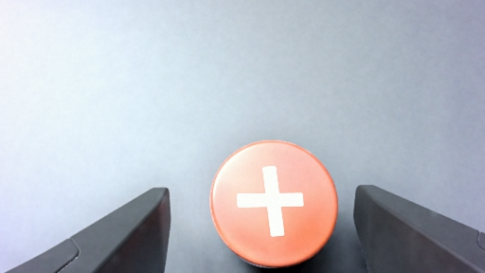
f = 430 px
Query: The spot at (65,43) or the spot at (326,147) — which is the hand nearer to?
Result: The spot at (326,147).
Query: Along the gripper's pointing direction, how far is the fingertip plane from the spot at (13,22)?
Result: Approx. 5.3 centimeters.
Query: Tell me how to nudge the arm so it's aiming right at the spot at (13,22).
Result: 8.1 centimeters to the left; 4.2 centimeters up.
